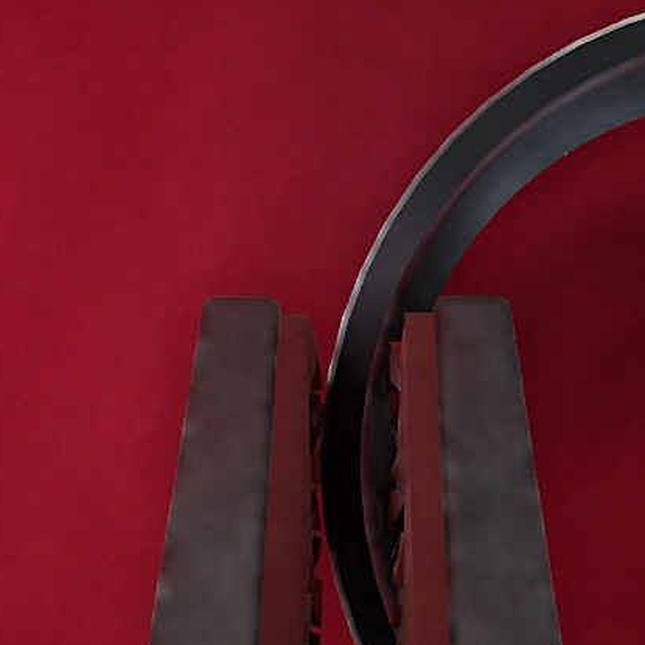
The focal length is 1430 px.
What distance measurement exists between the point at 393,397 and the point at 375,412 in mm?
10

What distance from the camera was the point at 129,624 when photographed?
14.5cm

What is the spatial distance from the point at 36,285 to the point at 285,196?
0.089 ft

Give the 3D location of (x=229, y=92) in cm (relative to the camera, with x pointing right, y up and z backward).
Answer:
(-1.0, 2.4, -14.7)

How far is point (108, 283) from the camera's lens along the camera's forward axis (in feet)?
0.482

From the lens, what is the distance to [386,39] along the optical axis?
146mm

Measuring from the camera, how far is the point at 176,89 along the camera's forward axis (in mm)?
147

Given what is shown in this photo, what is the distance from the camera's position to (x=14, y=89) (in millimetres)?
148

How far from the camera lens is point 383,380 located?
0.376 ft

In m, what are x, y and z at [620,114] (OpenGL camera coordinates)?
(0.024, 0.017, -0.115)

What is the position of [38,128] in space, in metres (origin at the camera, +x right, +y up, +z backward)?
(-0.029, 0.020, -0.148)

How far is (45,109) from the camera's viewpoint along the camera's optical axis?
148 millimetres

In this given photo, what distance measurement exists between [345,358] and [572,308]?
1.75 inches

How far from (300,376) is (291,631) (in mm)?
20

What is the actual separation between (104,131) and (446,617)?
0.081 m

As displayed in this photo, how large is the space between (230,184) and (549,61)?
0.158 ft

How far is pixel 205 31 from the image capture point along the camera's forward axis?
0.483ft

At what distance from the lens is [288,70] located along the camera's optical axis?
146mm
